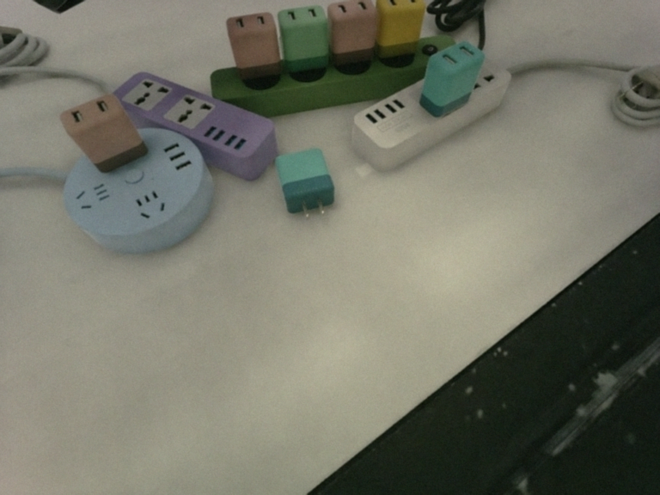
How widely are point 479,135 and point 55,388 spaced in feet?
1.31

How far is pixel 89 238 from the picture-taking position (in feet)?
0.99

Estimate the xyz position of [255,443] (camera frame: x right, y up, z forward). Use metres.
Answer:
(-0.046, -0.122, 0.227)

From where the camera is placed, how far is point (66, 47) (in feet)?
1.40

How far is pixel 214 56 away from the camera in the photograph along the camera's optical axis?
41.5cm

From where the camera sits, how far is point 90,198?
28.2cm

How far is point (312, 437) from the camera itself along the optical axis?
0.23m

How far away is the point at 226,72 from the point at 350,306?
0.841 feet

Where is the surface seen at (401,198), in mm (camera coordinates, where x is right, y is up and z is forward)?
(62, 43, 316)

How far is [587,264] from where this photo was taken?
0.927 feet

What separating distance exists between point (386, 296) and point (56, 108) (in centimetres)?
38.5

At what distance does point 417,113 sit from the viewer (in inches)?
12.64

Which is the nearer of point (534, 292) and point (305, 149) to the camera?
point (534, 292)

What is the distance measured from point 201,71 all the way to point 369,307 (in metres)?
0.32

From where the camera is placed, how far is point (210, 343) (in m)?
0.26

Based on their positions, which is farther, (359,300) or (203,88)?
(203,88)

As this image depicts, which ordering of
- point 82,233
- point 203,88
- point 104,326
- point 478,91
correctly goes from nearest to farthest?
point 104,326, point 82,233, point 478,91, point 203,88
